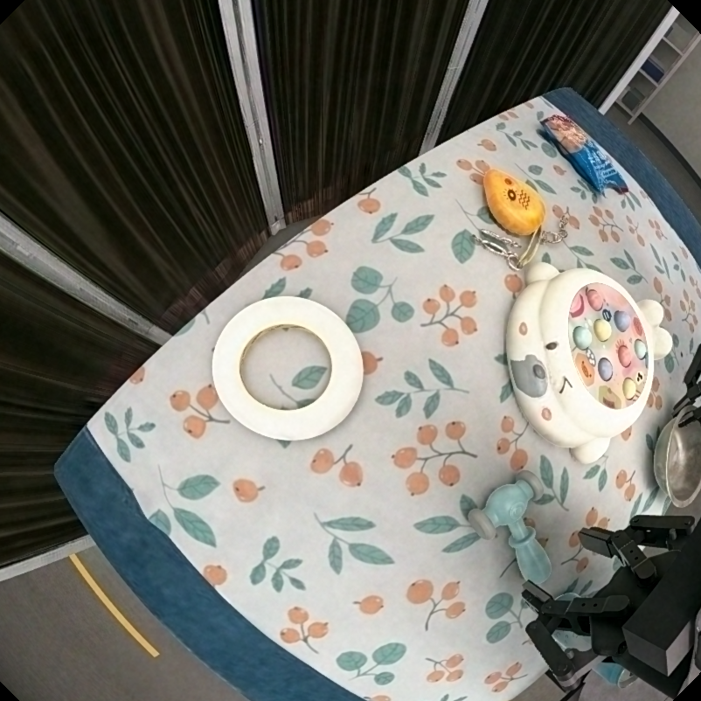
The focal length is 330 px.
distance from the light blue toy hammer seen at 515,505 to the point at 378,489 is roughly 12.5 centimeters
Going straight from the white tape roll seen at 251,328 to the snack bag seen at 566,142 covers 54.3 centimeters.
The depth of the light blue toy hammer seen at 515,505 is 24.0 centimeters.
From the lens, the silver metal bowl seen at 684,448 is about 28.6 centimeters away.
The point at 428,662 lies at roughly 23.0 centimeters from the camera.
